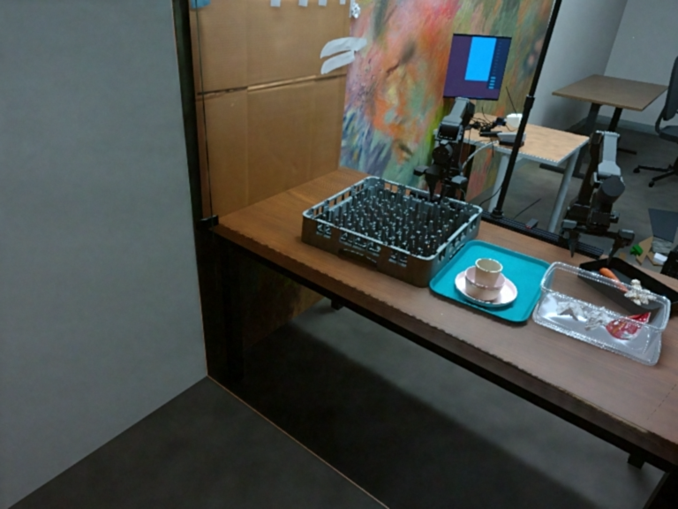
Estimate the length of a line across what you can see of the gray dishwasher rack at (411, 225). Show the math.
Physical span ≈ 52.8 cm
Opposite edges: (312, 207), (458, 249)
Span in the image = sqrt((458 - 312)^2 + (249 - 207)^2) = 152 px
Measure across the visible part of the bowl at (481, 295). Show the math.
Physical span ≈ 10.0 cm
Opposite edges: (465, 285), (498, 294)
Span in the image = sqrt((498 - 465)^2 + (294 - 285)^2) = 34 px
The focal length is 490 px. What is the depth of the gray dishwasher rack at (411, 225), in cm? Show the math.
Depth = focal length * physical span / span in the image = 490 * 52.8 / 152 = 170.2 cm
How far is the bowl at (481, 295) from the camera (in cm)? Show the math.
Depth = focal length * physical span / span in the image = 490 * 10.0 / 34 = 144.1 cm
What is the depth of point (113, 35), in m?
1.350
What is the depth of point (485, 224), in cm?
196.4
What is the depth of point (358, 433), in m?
1.967
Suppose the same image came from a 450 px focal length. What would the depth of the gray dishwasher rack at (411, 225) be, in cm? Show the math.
Depth = focal length * physical span / span in the image = 450 * 52.8 / 152 = 156.3 cm
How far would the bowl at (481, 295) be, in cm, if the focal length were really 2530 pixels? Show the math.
Depth = focal length * physical span / span in the image = 2530 * 10.0 / 34 = 744.1 cm
